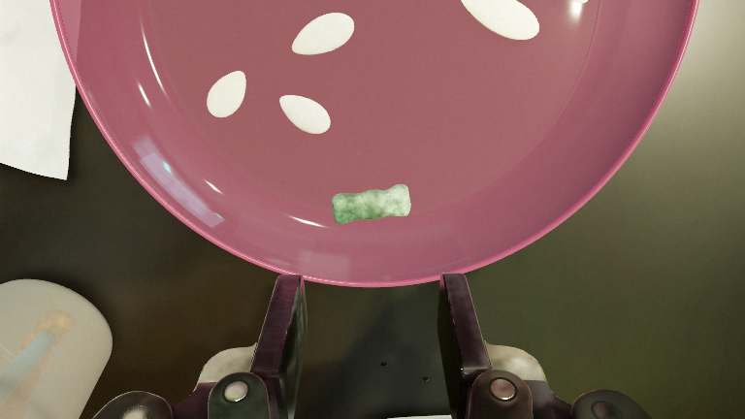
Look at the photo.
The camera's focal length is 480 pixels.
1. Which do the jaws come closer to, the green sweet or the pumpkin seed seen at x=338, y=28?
the green sweet
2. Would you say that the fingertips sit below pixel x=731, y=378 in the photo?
no
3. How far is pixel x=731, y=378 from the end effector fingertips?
21.2 cm
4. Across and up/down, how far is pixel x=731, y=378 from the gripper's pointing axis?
right by 18.0 cm, down by 9.8 cm
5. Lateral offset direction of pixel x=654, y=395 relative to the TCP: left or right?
right
